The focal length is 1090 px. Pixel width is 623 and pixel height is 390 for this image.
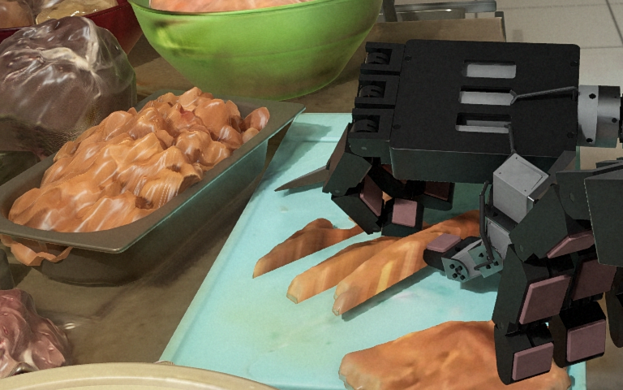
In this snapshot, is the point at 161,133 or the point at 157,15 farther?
the point at 157,15

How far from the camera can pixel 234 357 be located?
2.624 feet

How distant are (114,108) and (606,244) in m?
0.717

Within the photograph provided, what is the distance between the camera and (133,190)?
3.069 feet

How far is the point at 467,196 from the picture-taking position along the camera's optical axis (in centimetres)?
100.4

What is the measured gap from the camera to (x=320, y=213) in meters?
0.997

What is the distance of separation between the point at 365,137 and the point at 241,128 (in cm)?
32.9

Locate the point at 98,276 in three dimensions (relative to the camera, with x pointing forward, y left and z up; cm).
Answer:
(90.4, 17.7, -6.8)

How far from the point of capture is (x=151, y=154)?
0.945 metres

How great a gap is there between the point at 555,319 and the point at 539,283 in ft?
0.204

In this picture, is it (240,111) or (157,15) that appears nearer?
(240,111)

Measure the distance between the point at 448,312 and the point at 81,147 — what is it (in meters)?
0.386

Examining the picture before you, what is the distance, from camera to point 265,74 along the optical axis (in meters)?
1.229

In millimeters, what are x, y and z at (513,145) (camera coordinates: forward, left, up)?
(760, -141, 34)

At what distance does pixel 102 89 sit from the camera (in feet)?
3.493

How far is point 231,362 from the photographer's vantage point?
2.603 feet

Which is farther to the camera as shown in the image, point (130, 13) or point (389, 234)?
point (130, 13)
